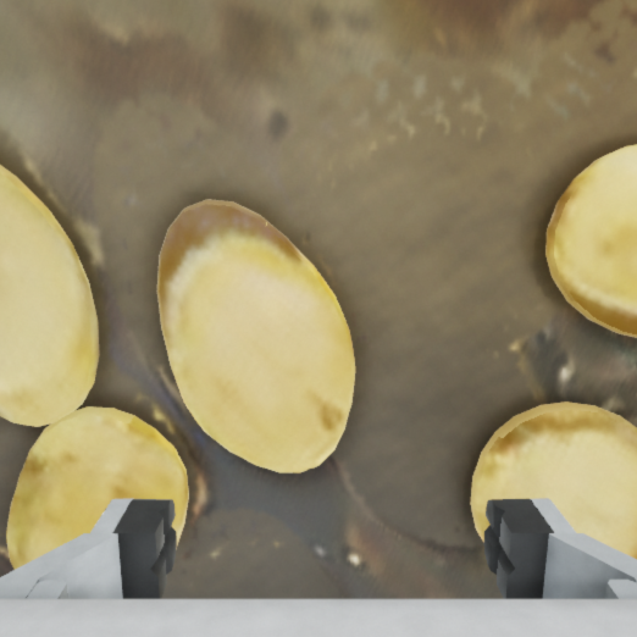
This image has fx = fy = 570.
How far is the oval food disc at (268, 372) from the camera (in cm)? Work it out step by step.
Real size ≈ 10.7 cm
Edges: (206, 200), (304, 470)
Apparent size = √((304 - 206)² + (470 - 200)²) = 287 px
Distance = focal length · real size / apparent size = 570 · 10.7 / 287 = 21.3 cm
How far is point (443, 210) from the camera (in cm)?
20.9
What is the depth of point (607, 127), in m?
0.203
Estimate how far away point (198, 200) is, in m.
0.208
